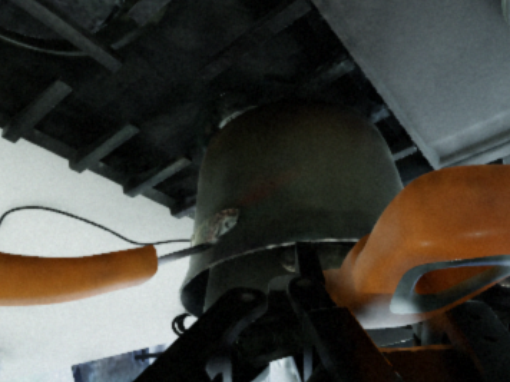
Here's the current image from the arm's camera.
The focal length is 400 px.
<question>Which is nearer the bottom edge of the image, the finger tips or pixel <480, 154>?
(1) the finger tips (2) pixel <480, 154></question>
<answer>(1)</answer>
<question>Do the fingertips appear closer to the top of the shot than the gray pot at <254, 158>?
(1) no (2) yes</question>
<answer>(1)</answer>
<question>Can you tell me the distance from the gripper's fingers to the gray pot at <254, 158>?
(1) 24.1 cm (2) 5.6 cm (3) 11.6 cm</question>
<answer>(3)</answer>
